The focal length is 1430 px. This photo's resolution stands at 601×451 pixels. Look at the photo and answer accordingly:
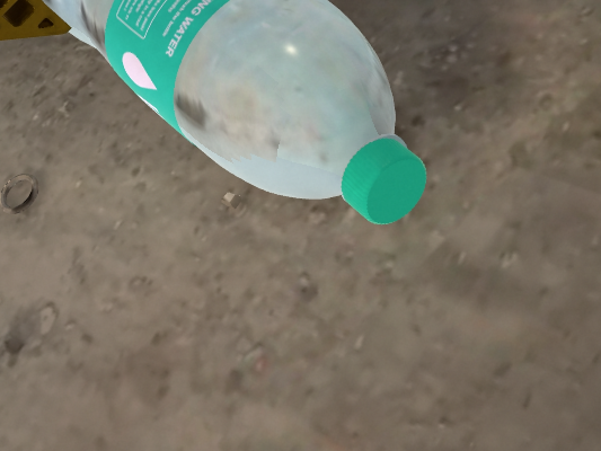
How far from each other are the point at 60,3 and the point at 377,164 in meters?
0.21

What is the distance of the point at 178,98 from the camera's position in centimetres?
59.3

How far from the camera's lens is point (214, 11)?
58.5 centimetres

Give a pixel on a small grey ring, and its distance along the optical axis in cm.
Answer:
(3, 197), 69.1 cm

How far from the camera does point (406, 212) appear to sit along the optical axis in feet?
1.82

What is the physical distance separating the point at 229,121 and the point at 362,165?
6.3 cm

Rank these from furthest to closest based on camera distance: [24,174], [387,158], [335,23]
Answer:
[24,174] > [335,23] > [387,158]

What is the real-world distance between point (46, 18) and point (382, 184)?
0.16 metres

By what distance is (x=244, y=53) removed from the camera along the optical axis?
567mm

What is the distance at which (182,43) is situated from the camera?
23.21 inches

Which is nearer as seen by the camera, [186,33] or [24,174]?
[186,33]

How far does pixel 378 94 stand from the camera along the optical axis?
56.2 cm

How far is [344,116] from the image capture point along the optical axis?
55.1 centimetres

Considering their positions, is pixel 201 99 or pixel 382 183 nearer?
pixel 382 183

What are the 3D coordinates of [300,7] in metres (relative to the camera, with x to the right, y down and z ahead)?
(0.000, -0.088, 0.577)

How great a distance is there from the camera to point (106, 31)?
630 millimetres

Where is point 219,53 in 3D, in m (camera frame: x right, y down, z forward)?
(-0.033, -0.069, 0.574)

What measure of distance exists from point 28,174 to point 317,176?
19.2 cm
